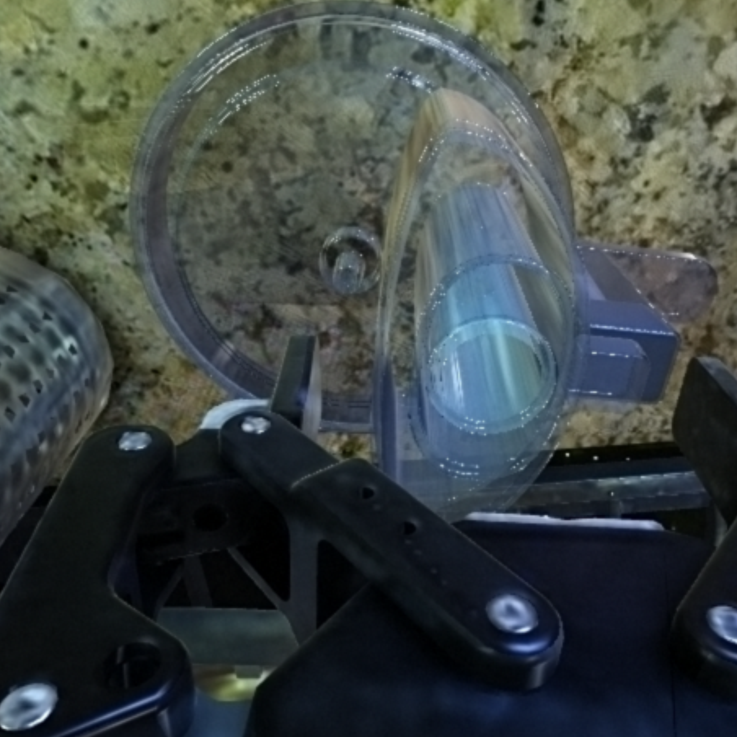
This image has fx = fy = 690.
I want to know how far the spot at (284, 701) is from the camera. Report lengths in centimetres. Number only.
7.3
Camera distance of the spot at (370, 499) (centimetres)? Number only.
9.3
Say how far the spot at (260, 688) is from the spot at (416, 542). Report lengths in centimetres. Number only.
2.4
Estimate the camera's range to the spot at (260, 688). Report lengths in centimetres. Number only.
7.7
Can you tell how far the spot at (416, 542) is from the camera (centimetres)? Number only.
8.6
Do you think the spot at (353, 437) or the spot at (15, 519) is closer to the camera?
spot at (15, 519)
